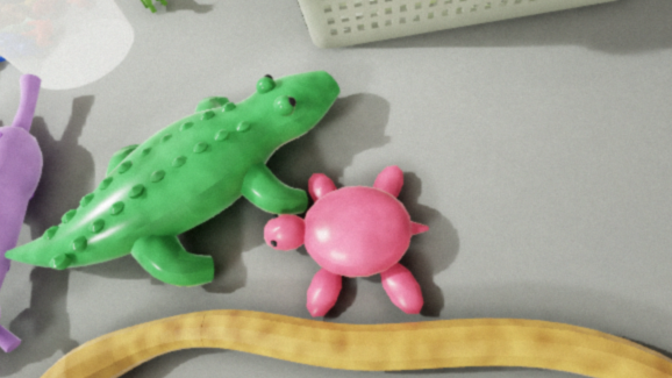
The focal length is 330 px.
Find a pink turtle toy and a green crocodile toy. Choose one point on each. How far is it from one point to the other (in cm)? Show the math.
Pink turtle toy: pixel (356, 245), depth ≈ 13.4 cm
Green crocodile toy: pixel (187, 166), depth ≈ 14.7 cm
Offset in the image plane ≈ 8.1 cm
Depth offset = 14.7 - 13.4 = 1.3 cm
Straight-line distance = √(offset in the image plane² + depth offset²) = √(8.1² + 1.3²) = 8.2 cm
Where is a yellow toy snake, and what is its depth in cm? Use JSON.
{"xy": [66, 376], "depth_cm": 12.7}
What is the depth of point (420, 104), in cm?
19.5
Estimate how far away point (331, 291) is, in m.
0.140
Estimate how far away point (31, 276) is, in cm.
17.2
